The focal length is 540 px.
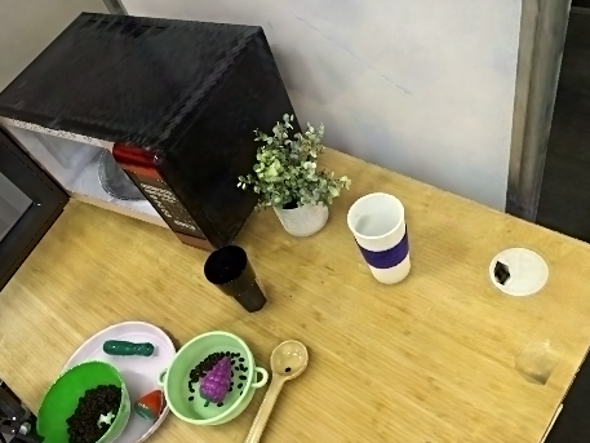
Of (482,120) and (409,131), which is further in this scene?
(409,131)

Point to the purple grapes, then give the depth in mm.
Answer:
[214, 384], 859 mm

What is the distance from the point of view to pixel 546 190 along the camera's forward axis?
1887 millimetres

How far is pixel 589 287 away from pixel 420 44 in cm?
46.7

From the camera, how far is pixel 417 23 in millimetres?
833

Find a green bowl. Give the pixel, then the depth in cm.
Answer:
(52, 428), 90.3 cm

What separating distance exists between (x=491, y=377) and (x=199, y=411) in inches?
18.72

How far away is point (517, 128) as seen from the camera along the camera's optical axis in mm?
856

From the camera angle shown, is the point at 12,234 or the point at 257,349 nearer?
the point at 257,349

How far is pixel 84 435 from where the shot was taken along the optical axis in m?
0.899

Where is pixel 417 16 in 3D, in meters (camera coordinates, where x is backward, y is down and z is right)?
(-0.823, -0.311, 0.187)

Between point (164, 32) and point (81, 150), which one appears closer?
point (164, 32)

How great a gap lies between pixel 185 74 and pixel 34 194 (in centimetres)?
47.7

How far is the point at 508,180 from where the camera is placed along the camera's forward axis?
956mm

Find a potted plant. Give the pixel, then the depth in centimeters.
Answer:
(306,195), 88.9 centimeters

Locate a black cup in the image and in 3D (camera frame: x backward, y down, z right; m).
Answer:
(247,295), at (-0.918, 0.127, -0.081)

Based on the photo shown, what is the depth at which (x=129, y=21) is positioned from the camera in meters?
1.138

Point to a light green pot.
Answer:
[180,390]

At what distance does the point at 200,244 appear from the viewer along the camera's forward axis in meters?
1.039

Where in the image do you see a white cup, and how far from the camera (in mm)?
(376,212), 876 mm

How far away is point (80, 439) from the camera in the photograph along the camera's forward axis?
0.897m

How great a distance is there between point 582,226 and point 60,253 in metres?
1.592

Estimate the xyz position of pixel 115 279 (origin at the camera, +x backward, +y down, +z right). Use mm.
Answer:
(-1125, 122, -371)
